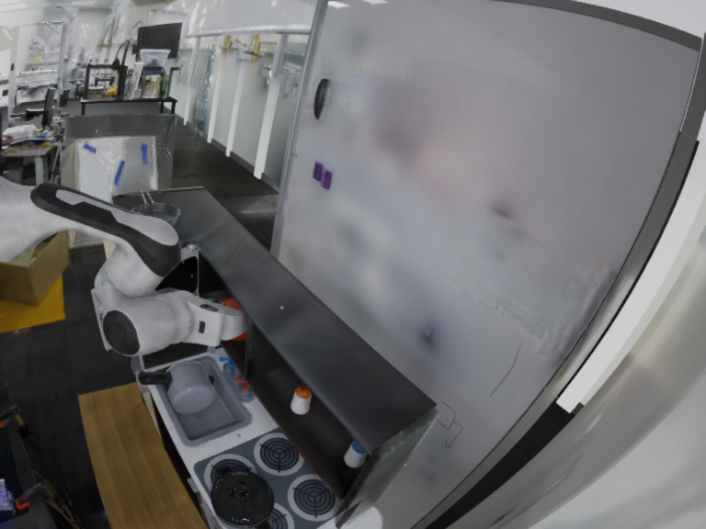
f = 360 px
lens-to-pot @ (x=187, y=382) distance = 768 mm
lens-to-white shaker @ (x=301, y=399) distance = 587 mm
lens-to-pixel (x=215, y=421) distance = 822 mm
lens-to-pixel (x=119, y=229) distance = 421 mm
